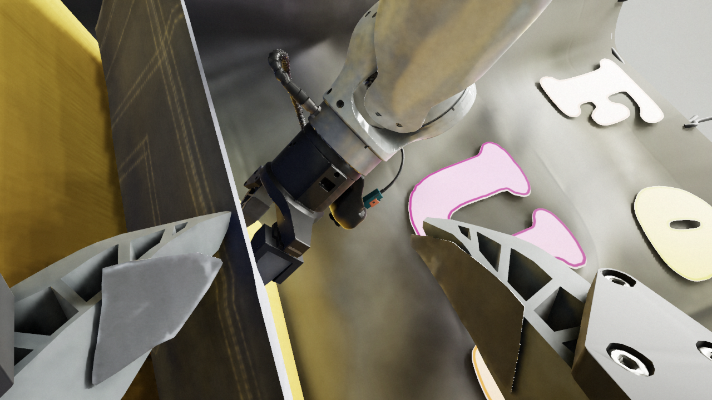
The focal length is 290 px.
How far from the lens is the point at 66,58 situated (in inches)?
8.57

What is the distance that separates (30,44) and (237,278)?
0.225 m

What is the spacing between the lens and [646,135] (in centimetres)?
87.7

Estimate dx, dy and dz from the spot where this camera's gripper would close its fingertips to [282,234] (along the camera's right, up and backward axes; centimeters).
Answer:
(-4.6, -1.3, -10.8)

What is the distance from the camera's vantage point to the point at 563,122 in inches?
34.12

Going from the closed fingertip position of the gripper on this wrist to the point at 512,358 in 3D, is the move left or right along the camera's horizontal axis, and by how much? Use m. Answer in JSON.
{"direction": "right", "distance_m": 0.047}

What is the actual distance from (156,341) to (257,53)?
79.4 centimetres

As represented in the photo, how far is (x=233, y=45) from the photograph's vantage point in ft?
2.301

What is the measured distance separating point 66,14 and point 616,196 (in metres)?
1.083

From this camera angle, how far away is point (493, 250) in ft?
0.297

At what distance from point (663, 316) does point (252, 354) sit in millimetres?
111

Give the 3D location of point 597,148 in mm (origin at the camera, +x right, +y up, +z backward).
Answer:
(700, 149, -835)

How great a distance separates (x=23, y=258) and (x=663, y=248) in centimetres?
111.1

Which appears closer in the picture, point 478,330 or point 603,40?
point 478,330

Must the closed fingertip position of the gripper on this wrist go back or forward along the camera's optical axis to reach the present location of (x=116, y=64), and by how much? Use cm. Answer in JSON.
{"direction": "forward", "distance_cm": 8.7}

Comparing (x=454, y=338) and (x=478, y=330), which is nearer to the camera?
(x=478, y=330)

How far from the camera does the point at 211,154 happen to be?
0.125 meters

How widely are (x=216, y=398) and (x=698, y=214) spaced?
1164mm

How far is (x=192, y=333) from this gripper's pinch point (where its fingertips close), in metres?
0.084

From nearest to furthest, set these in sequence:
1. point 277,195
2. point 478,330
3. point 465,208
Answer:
1. point 478,330
2. point 277,195
3. point 465,208

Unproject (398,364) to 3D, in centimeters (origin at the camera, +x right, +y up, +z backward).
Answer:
(8.5, -32.8, -57.5)

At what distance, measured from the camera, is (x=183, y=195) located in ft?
0.462

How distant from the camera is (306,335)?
0.633 metres

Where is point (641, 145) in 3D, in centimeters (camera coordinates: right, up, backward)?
(85.8, 16.3, -86.8)

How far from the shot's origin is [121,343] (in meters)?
0.064

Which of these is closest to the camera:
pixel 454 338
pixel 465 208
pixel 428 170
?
pixel 454 338

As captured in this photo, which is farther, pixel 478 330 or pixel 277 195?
pixel 277 195
